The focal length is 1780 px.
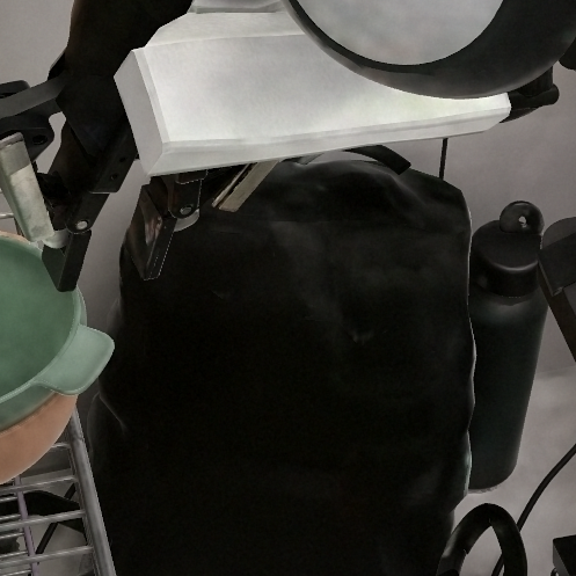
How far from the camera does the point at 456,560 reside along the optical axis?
1.546m

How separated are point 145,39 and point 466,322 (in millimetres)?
886

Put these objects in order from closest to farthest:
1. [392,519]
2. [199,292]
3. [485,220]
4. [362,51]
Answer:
1. [362,51]
2. [199,292]
3. [392,519]
4. [485,220]

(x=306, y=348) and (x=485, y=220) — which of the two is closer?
(x=306, y=348)

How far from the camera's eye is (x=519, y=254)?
1553 millimetres

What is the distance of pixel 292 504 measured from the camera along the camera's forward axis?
60.45 inches

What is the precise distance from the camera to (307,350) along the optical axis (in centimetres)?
145.6

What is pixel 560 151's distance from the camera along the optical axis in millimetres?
1650

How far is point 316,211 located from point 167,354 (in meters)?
0.170

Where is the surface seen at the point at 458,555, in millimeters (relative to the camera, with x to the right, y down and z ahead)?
(149, 234, 1553)

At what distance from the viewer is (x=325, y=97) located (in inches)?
22.58

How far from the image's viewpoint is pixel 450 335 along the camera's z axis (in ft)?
4.798

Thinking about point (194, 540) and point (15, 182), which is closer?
point (15, 182)

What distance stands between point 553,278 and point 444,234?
672mm

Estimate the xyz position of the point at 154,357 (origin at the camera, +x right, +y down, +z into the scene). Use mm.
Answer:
(-110, 57, 1466)

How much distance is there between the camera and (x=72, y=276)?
0.723m

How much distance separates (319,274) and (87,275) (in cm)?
23.6

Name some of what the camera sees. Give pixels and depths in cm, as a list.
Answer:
- bowl (33, 438): 72.6 cm
